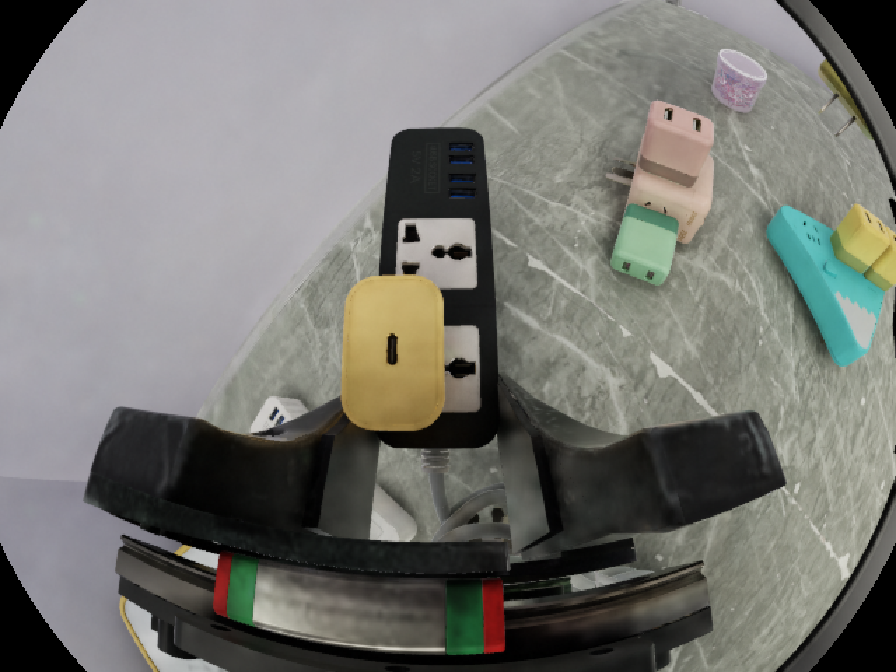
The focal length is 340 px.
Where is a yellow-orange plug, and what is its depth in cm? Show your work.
Position in the image: (378, 312)
Opposite edges: (393, 276), (393, 430)
Span in the image = 430 - 276 = 154 px
Physical span ≈ 4.2 cm
Depth = focal length × physical span / span in the image = 340 × 4.2 / 154 = 9.3 cm
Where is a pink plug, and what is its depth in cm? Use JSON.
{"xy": [678, 146], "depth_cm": 14.2}
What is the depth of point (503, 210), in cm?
26.8
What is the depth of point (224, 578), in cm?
2.3
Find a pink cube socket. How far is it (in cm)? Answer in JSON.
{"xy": [683, 202], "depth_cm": 17.3}
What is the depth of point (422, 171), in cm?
15.1
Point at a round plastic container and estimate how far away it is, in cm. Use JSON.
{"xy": [732, 88], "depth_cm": 19.9}
